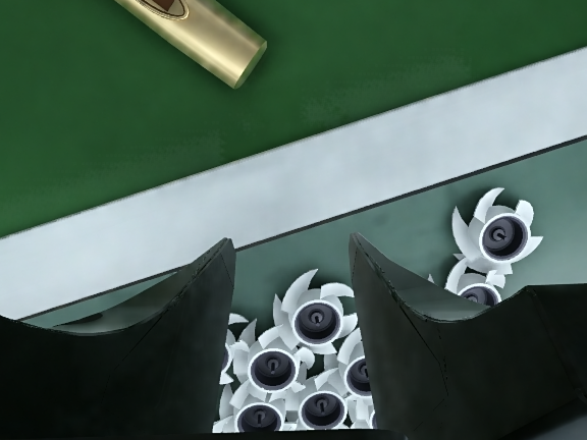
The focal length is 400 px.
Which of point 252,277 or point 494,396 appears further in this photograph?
point 252,277

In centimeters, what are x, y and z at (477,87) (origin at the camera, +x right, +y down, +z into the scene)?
(8.7, -6.3, 18.5)

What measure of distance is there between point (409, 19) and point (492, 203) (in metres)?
0.10

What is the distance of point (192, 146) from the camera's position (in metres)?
0.20

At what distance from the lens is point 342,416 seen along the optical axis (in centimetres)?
21.5

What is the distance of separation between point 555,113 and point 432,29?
0.07m

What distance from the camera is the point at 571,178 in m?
0.20

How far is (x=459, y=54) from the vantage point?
0.19 m

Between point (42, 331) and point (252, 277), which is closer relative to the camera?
point (42, 331)

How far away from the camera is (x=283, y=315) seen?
209 millimetres

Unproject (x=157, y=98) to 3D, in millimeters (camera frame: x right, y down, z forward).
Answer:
(-63, -58, 188)

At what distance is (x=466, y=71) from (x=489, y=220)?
2.85 inches

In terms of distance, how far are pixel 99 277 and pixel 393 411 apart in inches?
6.41

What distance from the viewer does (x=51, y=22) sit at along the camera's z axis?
0.582 feet

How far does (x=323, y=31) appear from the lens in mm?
182

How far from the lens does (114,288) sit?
213mm
